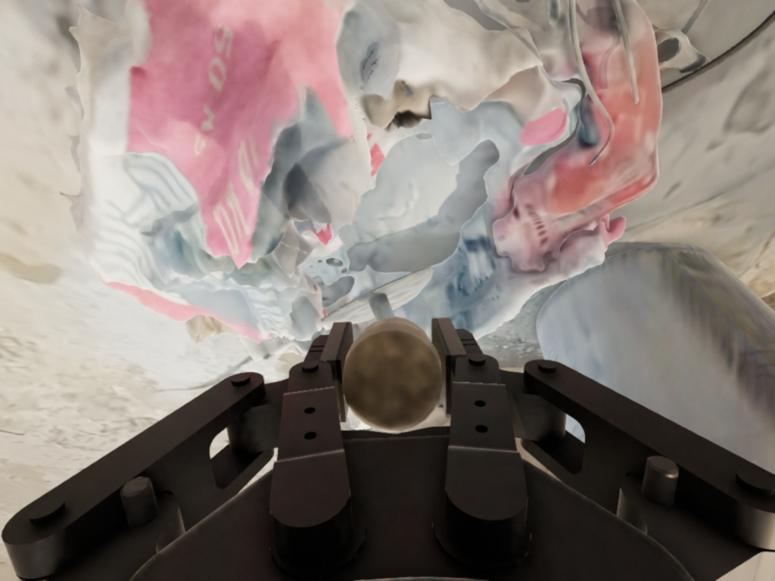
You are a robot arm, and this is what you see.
[INFO] TCP delta to the dark cord: right: 28.4 cm / up: 16.8 cm / forward: 21.9 cm
